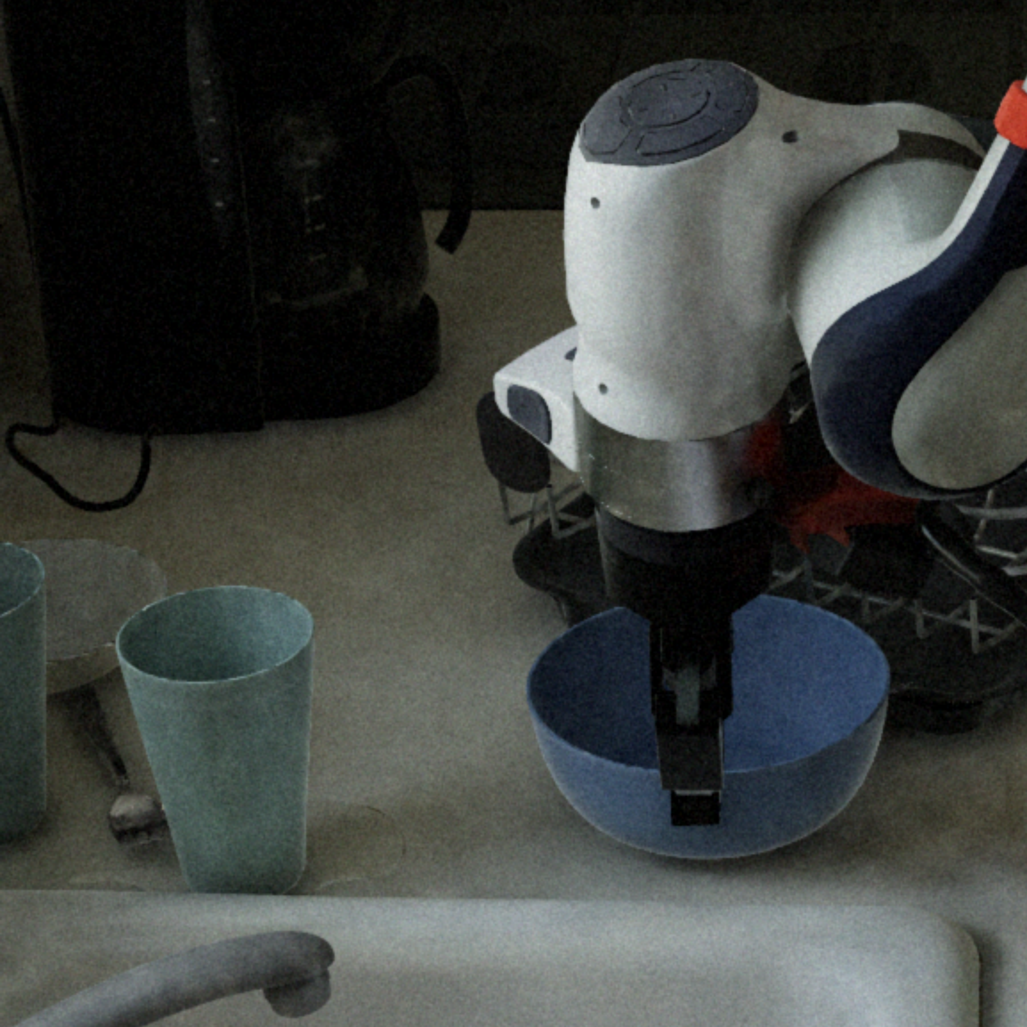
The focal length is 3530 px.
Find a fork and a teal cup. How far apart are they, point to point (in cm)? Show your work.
Fork: at (84, 698), depth ~ 177.4 cm
Teal cup: at (223, 687), depth ~ 153.6 cm
Gap across the image ~ 10.1 cm
Depth gap = 177.4 - 153.6 = 23.8 cm
Straight-line distance = sqrt(gap across the image**2 + depth gap**2) = sqrt(10.1**2 + 23.8**2) = 25.9 cm
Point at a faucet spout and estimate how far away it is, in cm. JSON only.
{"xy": [109, 1018], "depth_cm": 128.8}
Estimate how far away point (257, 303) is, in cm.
204.6
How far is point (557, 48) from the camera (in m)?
2.553
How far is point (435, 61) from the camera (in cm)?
206.1
